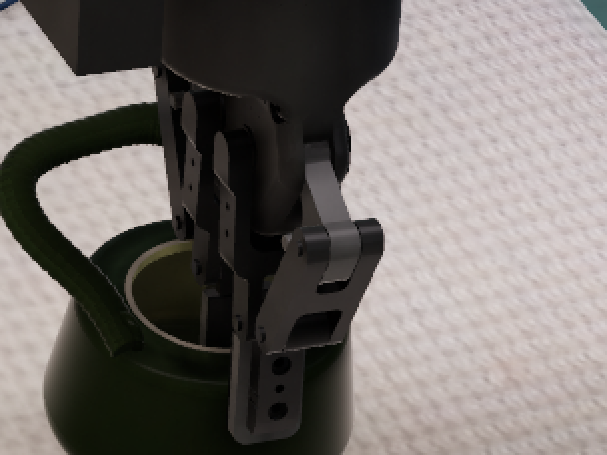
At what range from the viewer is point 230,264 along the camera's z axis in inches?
53.28

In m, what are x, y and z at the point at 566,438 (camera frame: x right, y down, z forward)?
(0.089, 0.072, 1.550)

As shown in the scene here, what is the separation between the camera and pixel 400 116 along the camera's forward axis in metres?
1.692

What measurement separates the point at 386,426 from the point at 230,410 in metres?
0.164

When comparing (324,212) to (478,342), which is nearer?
(324,212)

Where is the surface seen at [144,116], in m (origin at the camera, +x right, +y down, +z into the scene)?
(-0.050, -0.035, 1.452)

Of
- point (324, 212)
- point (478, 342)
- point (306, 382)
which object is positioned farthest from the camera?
point (478, 342)

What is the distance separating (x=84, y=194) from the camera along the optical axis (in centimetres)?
163.1

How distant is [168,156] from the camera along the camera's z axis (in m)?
1.407

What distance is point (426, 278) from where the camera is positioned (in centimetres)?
161.4

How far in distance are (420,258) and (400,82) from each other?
0.356ft

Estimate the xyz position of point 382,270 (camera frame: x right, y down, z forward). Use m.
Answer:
(0.028, 0.015, 1.615)

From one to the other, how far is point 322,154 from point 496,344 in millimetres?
277

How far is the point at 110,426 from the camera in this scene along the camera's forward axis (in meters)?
1.404

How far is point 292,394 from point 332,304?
0.056 meters

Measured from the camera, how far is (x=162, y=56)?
52.17 inches

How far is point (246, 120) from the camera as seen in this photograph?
1342 millimetres

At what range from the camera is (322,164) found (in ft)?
4.344

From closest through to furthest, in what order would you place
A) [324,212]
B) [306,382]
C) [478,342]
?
[324,212] → [306,382] → [478,342]

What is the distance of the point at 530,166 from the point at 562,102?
0.149 ft

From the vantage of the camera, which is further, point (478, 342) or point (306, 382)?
point (478, 342)
